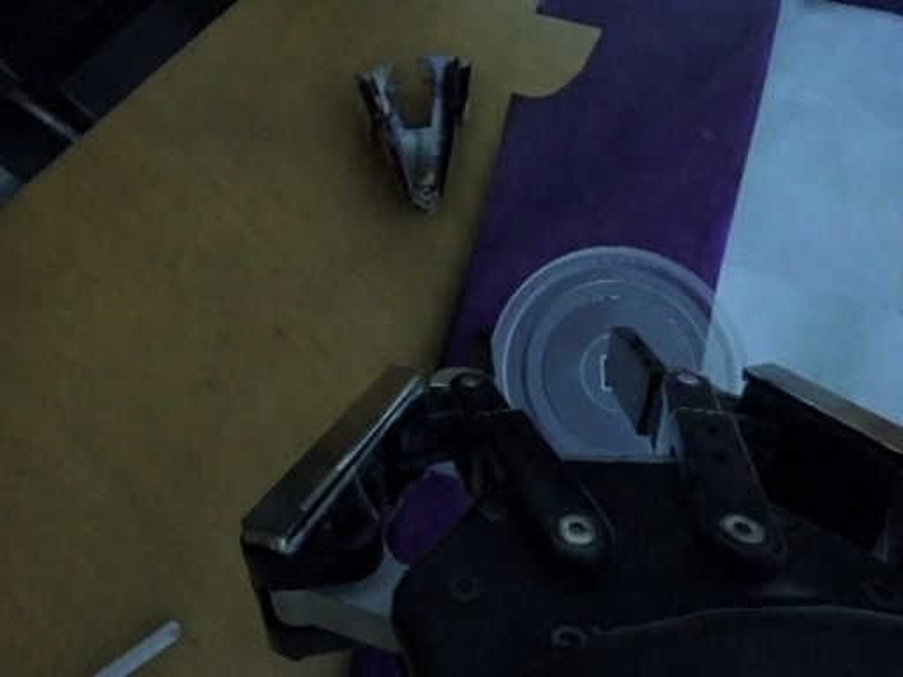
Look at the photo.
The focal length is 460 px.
**fingers to the small dark staple remover located at (418, 177) how far
Answer in a sentence.**
That's about 3.3 inches.

